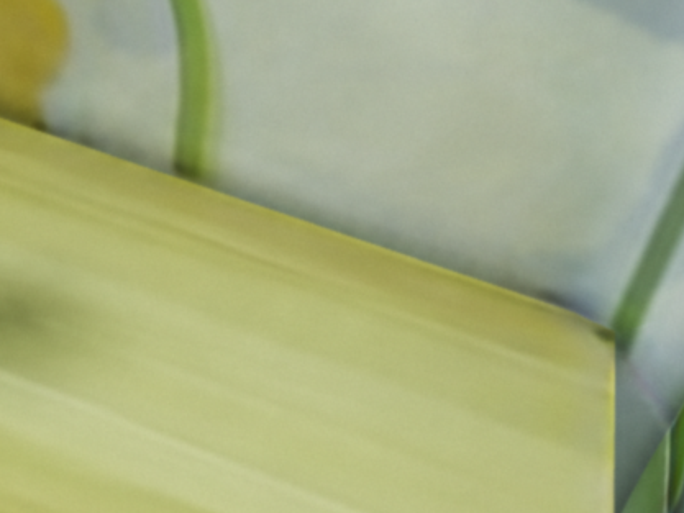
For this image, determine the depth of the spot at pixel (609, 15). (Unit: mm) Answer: Maybe 337 millimetres.
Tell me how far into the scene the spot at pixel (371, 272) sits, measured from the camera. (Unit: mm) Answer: Depth: 374 millimetres.
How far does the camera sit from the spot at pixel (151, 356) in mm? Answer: It's roughly 302 millimetres from the lens.
